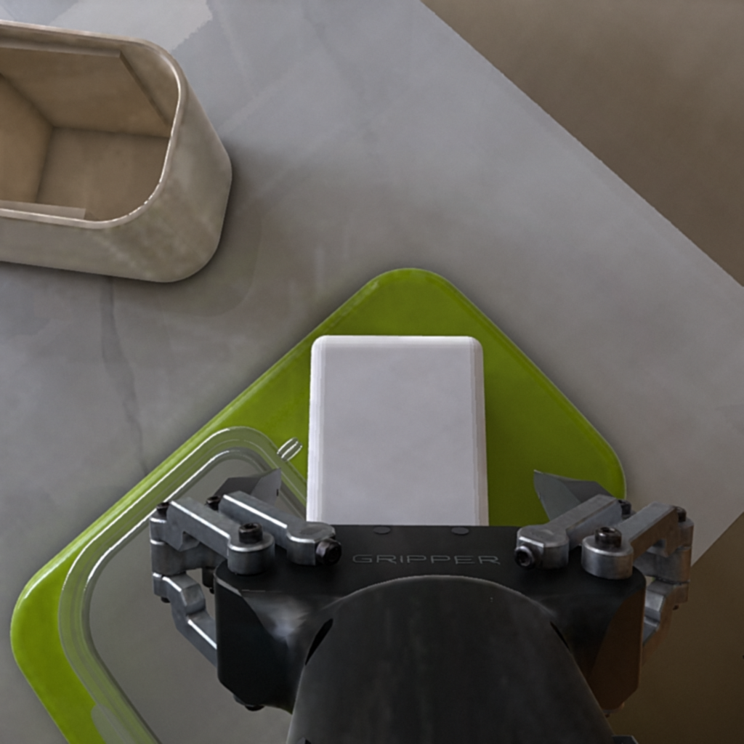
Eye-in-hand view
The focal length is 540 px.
Q1. Compared with the jaws, is pixel column 264, row 65 on the left or the right?
A1. left

Q2. fingertips to pixel column 264, row 65, forward component along the gripper's pointing direction only (mm)?
A2. ~221 millimeters

Q3. teleop check: sideways distance from claw to pixel column 30, row 288 (mm)?
A3. 273 millimeters to the left

Q4. Pixel column 30, row 288 is how far from the camera (mm)?
A4. ~400 millimeters

Q5. fingertips to pixel column 394, row 279 under 300 millimeters? Answer yes or no.
A5. yes

